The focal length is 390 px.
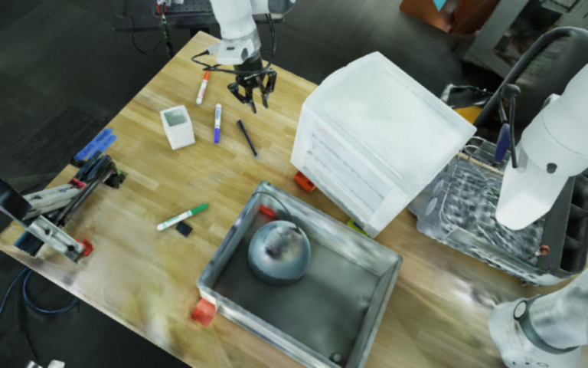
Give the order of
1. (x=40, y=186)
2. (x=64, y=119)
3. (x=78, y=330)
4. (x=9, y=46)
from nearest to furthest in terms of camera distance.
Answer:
(x=78, y=330), (x=40, y=186), (x=64, y=119), (x=9, y=46)

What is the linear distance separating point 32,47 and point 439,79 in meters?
2.399

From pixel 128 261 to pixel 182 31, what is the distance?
1851 millimetres

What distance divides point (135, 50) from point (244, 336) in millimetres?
1957

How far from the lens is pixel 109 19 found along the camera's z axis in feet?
7.825

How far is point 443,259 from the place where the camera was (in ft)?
3.517

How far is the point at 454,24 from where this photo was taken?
2.461m

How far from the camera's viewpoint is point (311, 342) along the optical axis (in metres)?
0.927

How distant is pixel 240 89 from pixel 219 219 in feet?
1.501

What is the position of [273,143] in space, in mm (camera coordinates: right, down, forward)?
(-61, -121, 1185)

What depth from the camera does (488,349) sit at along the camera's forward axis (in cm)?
97.1

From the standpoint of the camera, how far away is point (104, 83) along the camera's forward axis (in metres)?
2.151

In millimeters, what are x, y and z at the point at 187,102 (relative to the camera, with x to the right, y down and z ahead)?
(-330, -252, 1219)

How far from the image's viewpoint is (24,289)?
160.0 centimetres

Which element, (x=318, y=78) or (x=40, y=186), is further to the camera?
(x=318, y=78)

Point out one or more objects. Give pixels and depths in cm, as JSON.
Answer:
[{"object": "blue-grey sphere", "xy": [270, 255], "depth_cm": 91.7}, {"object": "white container", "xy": [181, 136], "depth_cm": 109.6}, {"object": "red tape", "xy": [206, 316], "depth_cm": 92.8}]

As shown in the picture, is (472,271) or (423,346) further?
(472,271)

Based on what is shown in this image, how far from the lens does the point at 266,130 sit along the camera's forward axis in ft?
3.952
